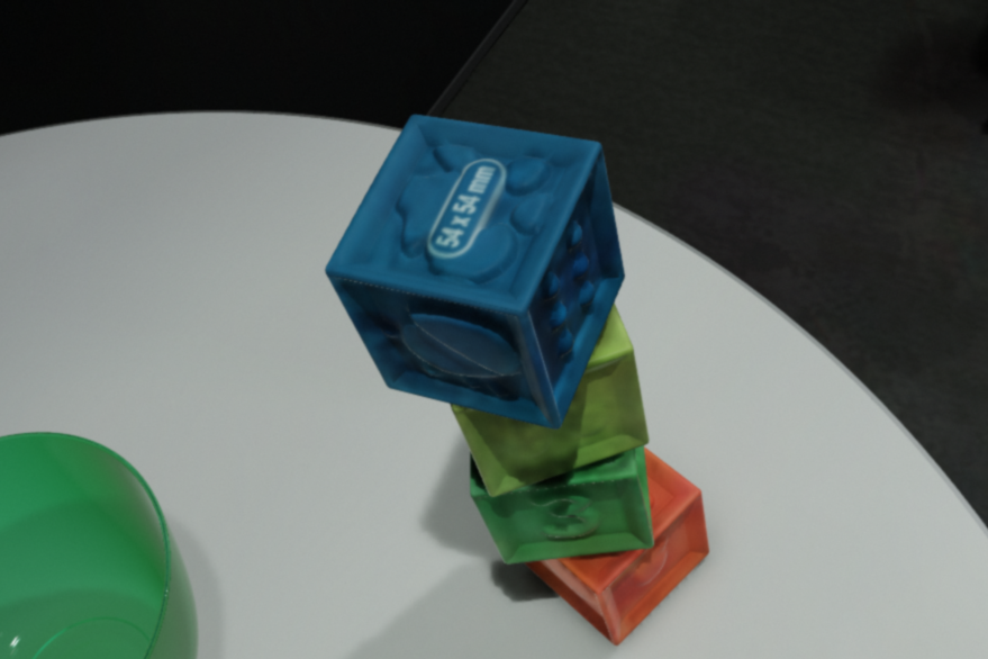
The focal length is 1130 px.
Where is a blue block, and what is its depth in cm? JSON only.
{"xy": [505, 264], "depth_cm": 26.8}
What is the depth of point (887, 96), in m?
1.53
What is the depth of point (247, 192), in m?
0.61
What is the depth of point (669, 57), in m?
1.65
